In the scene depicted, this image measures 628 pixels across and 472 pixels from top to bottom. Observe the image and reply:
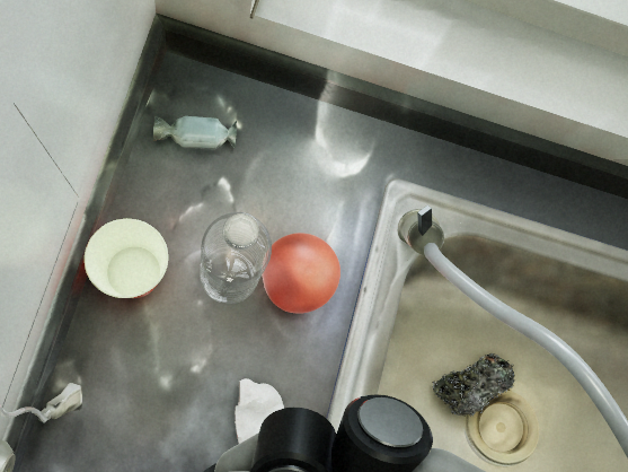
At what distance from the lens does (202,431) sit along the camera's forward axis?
0.764m

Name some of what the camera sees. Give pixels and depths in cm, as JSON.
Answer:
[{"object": "red tomato", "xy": [292, 289], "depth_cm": 74.6}, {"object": "red paper cup", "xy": [138, 261], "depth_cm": 78.4}, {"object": "dark grey scourer", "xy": [461, 387], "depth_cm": 94.6}]

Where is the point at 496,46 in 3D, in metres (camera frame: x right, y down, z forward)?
(0.190, -0.196, 0.784)

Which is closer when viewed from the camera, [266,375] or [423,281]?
[266,375]

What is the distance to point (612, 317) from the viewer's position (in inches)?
38.63

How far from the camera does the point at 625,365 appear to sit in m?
1.017

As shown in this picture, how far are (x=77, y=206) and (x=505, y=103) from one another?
0.441 metres

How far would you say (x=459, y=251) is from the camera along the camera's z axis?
2.964 feet

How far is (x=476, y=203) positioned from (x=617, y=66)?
20.7 centimetres

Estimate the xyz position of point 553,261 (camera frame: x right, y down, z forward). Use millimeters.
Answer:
(276, 29, 868)

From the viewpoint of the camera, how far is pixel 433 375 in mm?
976

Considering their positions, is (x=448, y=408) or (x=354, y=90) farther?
(x=448, y=408)

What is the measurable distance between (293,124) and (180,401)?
32.5 centimetres

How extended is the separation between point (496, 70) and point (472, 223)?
6.85 inches

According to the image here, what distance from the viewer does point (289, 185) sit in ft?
2.738

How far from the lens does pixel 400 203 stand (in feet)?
2.779

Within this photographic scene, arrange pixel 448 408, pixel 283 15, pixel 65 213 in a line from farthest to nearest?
pixel 448 408 → pixel 283 15 → pixel 65 213

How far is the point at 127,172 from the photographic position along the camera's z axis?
2.658 ft
